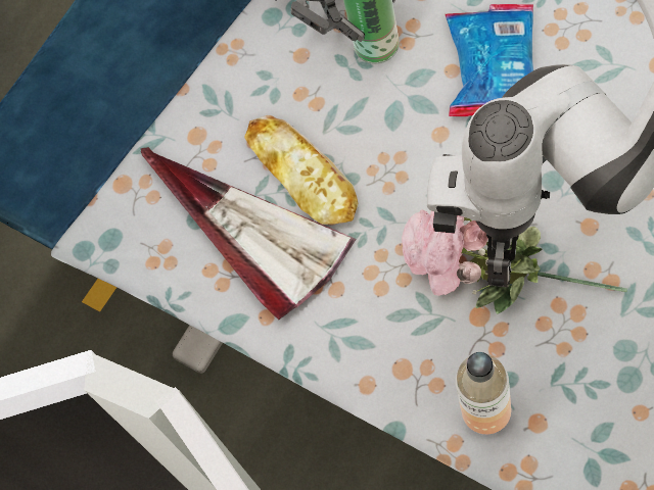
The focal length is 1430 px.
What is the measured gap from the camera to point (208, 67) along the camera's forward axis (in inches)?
82.03

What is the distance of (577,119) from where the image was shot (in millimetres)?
1539

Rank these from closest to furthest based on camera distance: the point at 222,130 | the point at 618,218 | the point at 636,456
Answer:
the point at 636,456 → the point at 618,218 → the point at 222,130

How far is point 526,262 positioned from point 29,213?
706mm

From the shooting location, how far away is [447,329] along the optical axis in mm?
1892

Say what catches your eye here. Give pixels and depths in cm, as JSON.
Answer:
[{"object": "golden snack packet", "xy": [327, 194], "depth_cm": 195.8}, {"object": "orange drink bottle", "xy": [493, 393], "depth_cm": 167.8}]

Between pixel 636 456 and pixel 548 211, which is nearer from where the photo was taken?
pixel 636 456

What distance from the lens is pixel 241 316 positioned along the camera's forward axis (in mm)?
1935

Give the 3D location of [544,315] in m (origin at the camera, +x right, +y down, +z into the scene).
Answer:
(0.285, 0.093, 1.881)

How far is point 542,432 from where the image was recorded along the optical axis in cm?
182.5

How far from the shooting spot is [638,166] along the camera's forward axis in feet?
4.95

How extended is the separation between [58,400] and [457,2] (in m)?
1.32

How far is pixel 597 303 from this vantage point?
1.88 meters

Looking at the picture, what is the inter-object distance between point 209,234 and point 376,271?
0.23 metres

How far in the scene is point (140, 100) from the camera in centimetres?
207.9

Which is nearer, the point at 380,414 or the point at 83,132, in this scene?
the point at 380,414

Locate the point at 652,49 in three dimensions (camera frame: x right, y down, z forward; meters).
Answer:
(0.455, -0.274, 2.003)

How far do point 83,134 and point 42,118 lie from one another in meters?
0.07
